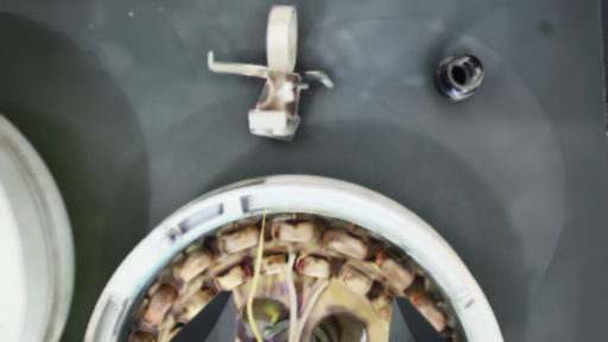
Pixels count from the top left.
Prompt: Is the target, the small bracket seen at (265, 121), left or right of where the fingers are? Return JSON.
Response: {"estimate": "left"}

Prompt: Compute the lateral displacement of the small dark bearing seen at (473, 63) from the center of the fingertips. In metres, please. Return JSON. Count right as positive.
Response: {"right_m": 0.081}

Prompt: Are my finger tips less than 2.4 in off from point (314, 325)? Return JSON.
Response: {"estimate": false}

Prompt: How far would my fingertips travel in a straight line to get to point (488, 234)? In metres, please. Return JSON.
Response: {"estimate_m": 0.175}

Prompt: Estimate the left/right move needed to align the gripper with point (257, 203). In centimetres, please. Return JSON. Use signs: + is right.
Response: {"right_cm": -2.7}

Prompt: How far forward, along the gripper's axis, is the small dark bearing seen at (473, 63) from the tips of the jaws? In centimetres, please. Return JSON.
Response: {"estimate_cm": 15.4}

